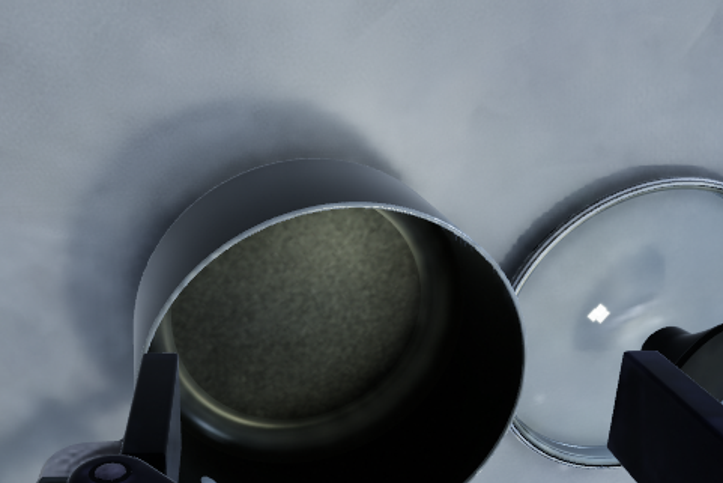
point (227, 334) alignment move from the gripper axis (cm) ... left: 3, then down: 8
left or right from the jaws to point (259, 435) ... left
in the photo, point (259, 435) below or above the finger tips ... below
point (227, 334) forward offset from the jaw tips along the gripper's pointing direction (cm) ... 21
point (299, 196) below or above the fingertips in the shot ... above
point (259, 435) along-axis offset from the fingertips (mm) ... 209
